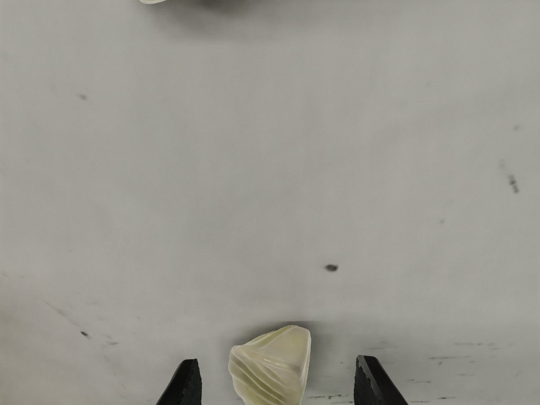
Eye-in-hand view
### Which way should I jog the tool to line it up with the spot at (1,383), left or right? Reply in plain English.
Compared with the jaws, the spot at (1,383) is off to the left.

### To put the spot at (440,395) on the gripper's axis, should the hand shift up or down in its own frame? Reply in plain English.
In the gripper's own frame, the vertical direction toward the spot at (440,395) is down.

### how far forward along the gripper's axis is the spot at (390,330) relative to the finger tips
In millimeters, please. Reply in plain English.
Along the tool axis, the spot at (390,330) sits beyond the tool tip by 21 mm.

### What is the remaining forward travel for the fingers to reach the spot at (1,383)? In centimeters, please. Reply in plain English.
Measured along the approach axis, the fingertips are short of the spot at (1,383) by 2.6 cm.

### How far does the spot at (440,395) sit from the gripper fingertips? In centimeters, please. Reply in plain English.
Measured at the fingertips, my distance to the spot at (440,395) is 9.5 cm.

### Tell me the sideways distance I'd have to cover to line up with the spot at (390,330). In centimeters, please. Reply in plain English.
The left/right displacement of the spot at (390,330) relative to the tool tip is 4.5 cm to the right.

